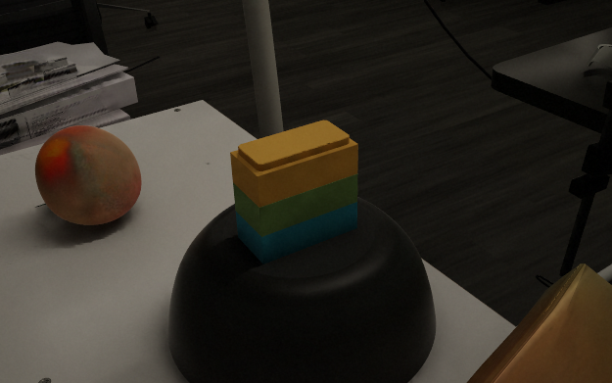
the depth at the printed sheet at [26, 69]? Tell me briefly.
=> Its depth is about 50.2 in.
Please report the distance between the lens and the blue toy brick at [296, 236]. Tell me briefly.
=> About 15.7 in from the camera.
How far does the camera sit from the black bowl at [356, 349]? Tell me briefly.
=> Its depth is about 14.9 in.
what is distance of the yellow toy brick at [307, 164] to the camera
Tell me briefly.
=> Depth: 15.0 in.
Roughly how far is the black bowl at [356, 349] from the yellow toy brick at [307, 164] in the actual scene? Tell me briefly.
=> Around 4.0 in, point to point.
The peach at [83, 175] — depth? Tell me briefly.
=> Close to 20.2 in.
